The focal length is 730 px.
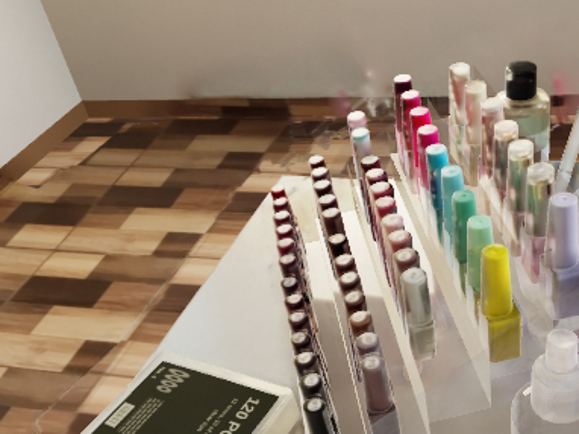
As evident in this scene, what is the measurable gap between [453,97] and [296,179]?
0.303m

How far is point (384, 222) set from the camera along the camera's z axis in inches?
20.13

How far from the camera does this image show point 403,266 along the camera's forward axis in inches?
18.61

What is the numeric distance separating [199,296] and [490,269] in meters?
0.356

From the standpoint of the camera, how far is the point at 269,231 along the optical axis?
2.519ft

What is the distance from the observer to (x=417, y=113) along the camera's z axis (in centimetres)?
55.6

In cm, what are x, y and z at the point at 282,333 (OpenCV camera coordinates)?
(-0.6, 10.0, 63.1)

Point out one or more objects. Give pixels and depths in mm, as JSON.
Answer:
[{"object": "grey nail polish", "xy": [416, 337], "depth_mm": 477}]

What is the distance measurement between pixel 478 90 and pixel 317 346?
0.225 metres

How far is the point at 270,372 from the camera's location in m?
0.593

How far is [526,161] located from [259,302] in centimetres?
30.6

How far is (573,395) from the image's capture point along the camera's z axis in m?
0.327

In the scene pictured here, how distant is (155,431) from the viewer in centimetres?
52.3

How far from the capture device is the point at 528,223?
44.1cm

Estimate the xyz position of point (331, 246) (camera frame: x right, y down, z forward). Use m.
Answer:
(0.032, 0.022, 0.545)
